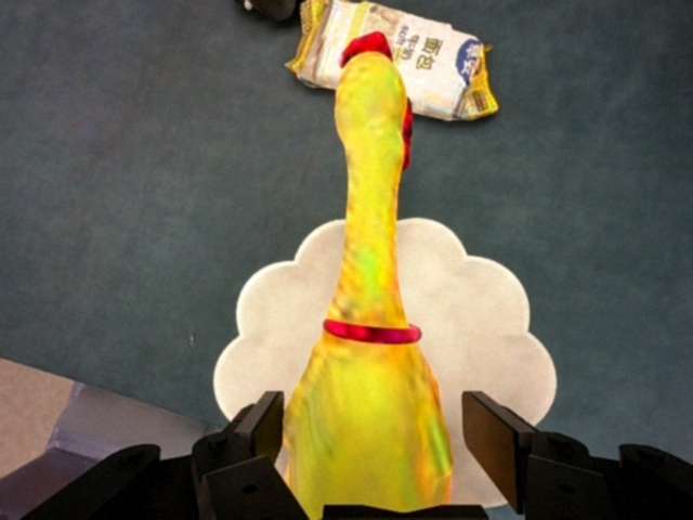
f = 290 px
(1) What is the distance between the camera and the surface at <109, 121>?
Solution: 13.7 inches
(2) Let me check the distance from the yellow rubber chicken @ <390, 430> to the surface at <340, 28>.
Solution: 14.9 inches
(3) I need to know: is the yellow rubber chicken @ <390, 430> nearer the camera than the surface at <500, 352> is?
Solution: yes
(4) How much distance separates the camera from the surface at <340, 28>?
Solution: 12.4 inches
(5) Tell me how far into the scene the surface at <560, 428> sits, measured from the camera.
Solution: 12.6 inches
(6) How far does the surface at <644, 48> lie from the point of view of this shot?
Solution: 13.9 inches
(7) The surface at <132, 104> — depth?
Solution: 13.8 inches
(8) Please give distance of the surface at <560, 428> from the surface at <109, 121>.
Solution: 24.9 inches
